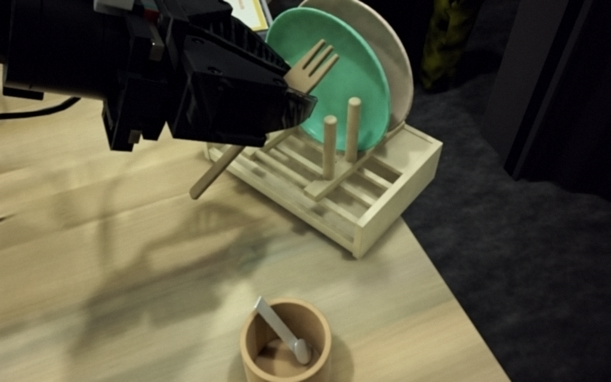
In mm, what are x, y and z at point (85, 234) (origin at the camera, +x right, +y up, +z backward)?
(-188, -37, -466)

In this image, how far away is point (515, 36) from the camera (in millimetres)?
1464

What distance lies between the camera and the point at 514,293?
4.537 ft

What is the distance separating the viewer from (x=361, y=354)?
394 millimetres

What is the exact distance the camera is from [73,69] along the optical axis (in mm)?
250

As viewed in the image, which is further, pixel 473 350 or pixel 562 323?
pixel 562 323

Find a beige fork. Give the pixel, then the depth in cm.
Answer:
(298, 78), 33.9 cm

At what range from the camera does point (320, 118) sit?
47.1 cm

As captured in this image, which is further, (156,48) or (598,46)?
(598,46)

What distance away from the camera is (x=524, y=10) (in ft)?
4.602

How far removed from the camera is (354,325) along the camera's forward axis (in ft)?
1.341

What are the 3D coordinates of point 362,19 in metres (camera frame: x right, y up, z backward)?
(0.043, 0.130, -0.413)

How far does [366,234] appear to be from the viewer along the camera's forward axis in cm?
42.7

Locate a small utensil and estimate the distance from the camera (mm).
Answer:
(302,354), 374 mm

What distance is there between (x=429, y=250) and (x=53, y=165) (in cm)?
112.7

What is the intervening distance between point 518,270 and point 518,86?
1.655 feet

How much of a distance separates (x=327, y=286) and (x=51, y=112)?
0.236 m

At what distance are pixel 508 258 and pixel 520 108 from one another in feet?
1.399

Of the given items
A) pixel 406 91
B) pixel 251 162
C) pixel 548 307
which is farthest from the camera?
pixel 548 307
